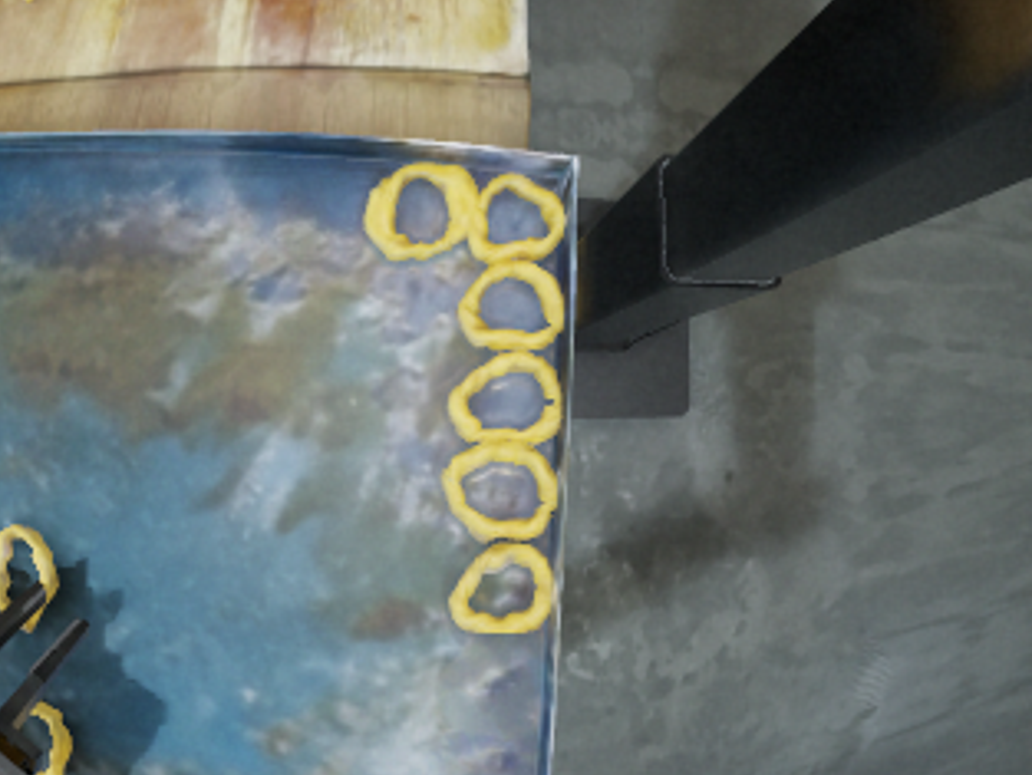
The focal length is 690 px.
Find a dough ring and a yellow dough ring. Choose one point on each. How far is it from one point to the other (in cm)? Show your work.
Dough ring: pixel (542, 605), depth ≈ 34.1 cm
Yellow dough ring: pixel (446, 176), depth ≈ 37.7 cm
Difference across the image ≈ 23.7 cm
Depth difference = 37.7 - 34.1 = 3.6 cm
Straight-line distance = sqrt(difference across the image^2 + depth difference^2) = sqrt(23.7^2 + 3.6^2) = 24.0 cm
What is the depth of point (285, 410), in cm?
35.1
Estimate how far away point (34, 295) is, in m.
0.340
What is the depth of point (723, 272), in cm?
72.4
